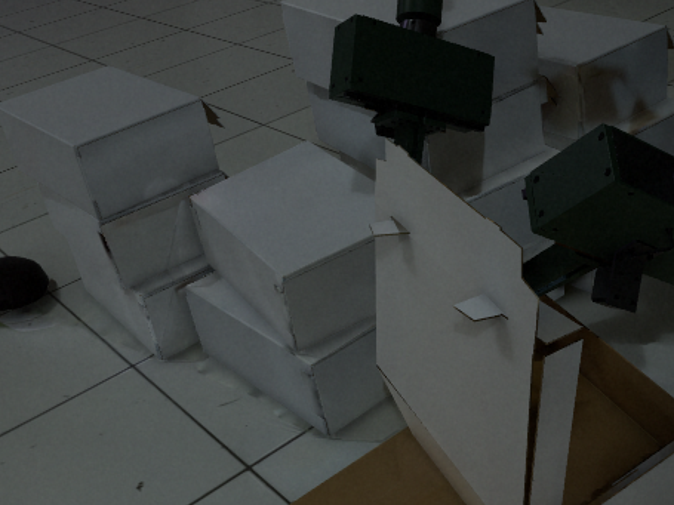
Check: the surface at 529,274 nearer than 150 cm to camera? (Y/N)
Y
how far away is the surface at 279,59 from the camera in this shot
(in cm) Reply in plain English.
That's 246.0 cm.
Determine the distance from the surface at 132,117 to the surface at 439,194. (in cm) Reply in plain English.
Just about 62.2 cm.
